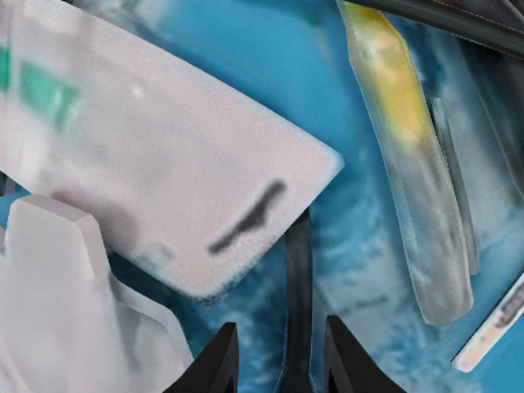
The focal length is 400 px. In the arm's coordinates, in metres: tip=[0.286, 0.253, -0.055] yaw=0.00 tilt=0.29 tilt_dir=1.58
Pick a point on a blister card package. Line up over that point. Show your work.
Blister card package: at (87, 123)
Spot straight below the gripper: (281, 313)
Gap right in the picture ≈ -0.052 m
Gap up in the picture ≈ 0.061 m
Picture right, in the arm's axes = (cos(yaw), sin(yaw)) = (cos(0.00), sin(0.00)) = (1.000, 0.000)
Picture up, in the arm's axes = (-sin(yaw), cos(yaw)) = (0.000, 1.000)
Move = gap right × picture right + gap up × picture up = -0.052 × (1.000, 0.000) + 0.061 × (0.000, 1.000) = (-0.052, 0.061) m
Target = tip + move = (0.286, 0.253) + (-0.052, 0.061) = (0.234, 0.314) m
Distance to move = √((-0.052)² + 0.061²) = 0.080 m
Lined up before moving (within 0.02 m)? 0.080 ≥ 0.02, so no
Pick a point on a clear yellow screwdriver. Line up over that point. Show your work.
Clear yellow screwdriver: at (398, 128)
Spot straight below the gripper: (281, 313)
Gap right in the picture ≈ 0.029 m
Gap up in the picture ≈ 0.058 m
Picture right, in the arm's axes = (cos(yaw), sin(yaw)) = (cos(0.00), sin(0.00)) = (1.000, 0.000)
Picture up, in the arm's axes = (-sin(yaw), cos(yaw)) = (0.000, 1.000)
Move = gap right × picture right + gap up × picture up = 0.029 × (1.000, 0.000) + 0.058 × (0.000, 1.000) = (0.029, 0.058) m
Target = tip + move = (0.286, 0.253) + (0.029, 0.058) = (0.315, 0.311) m
Distance to move = √(0.029² + 0.058²) = 0.065 m
Lined up before moving (within 0.02 m)? 0.065 ≥ 0.02, so no
